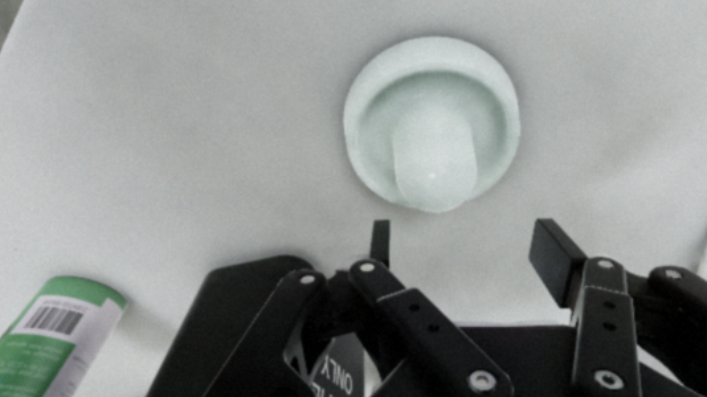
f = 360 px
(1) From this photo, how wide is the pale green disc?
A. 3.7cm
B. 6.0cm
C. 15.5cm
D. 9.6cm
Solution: D.
